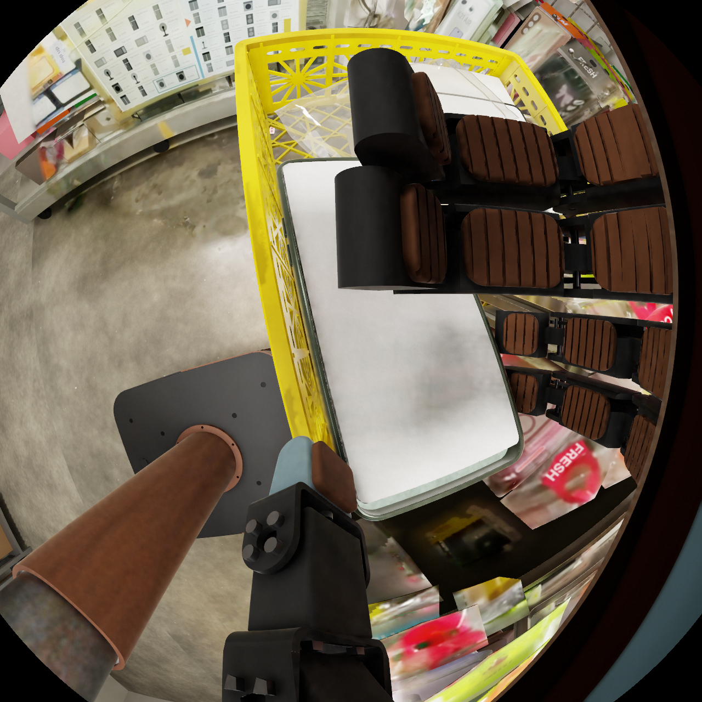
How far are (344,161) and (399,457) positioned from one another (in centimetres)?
15.0

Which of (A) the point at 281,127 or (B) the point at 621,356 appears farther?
(A) the point at 281,127

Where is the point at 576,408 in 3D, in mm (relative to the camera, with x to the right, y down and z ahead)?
(89, 23, 95)

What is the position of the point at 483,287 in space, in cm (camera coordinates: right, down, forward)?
(3.0, -1.4, 6.2)

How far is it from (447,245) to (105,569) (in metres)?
0.389

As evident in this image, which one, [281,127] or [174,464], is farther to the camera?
[174,464]

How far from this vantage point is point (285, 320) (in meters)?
0.181

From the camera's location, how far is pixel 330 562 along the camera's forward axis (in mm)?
56

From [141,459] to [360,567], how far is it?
86.6cm

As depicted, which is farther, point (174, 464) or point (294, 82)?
point (174, 464)

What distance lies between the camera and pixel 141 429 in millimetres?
661

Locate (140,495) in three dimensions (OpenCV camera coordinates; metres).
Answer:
(-0.302, 0.207, 0.324)

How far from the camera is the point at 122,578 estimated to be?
18.9cm

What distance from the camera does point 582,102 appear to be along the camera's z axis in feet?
0.686

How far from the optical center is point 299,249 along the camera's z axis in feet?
0.396

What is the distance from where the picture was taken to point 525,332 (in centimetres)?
11.4

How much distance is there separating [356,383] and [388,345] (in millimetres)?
20

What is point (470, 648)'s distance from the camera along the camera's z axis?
0.098 metres

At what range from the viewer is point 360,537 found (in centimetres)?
7.7

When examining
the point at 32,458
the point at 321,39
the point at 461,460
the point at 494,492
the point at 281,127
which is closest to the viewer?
the point at 461,460

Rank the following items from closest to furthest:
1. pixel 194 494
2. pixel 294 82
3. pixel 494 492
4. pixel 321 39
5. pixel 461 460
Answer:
pixel 461 460 < pixel 494 492 < pixel 321 39 < pixel 294 82 < pixel 194 494

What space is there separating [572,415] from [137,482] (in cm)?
52.3

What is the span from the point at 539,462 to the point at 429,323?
0.350 feet
